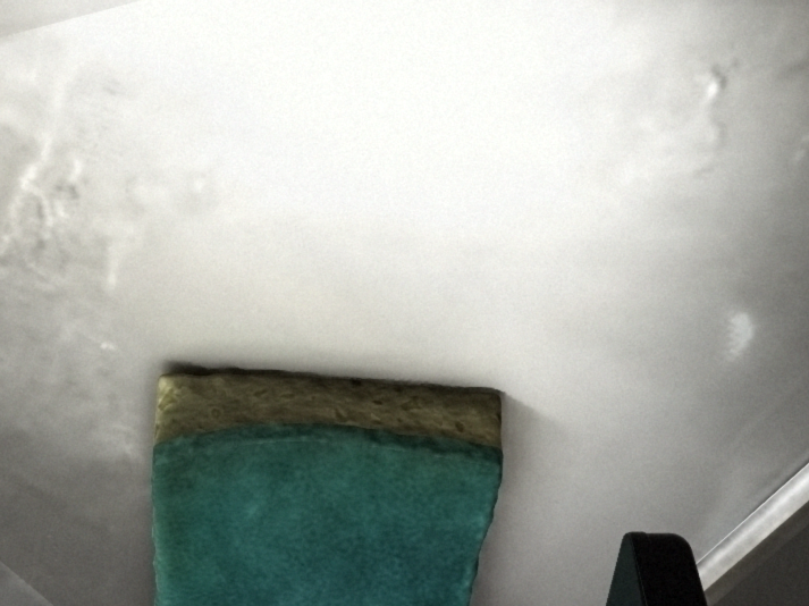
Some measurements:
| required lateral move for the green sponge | right |
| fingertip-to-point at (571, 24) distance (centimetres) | 11.1 |
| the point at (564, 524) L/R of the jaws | right |
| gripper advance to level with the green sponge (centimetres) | 7.1 |
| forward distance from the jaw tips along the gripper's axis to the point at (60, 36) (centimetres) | 9.9 |
